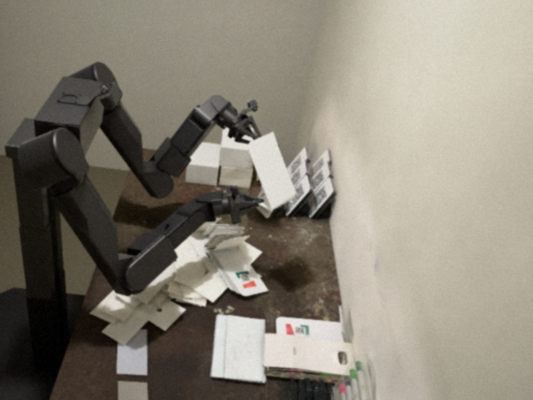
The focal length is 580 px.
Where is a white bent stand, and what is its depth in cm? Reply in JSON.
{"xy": [281, 188], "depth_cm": 169.5}
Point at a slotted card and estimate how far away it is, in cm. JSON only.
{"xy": [315, 356], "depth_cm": 160.7}
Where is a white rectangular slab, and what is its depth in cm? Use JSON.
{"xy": [244, 330], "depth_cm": 167.9}
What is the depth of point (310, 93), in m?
3.10
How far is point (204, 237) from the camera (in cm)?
196.6
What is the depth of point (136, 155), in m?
1.82
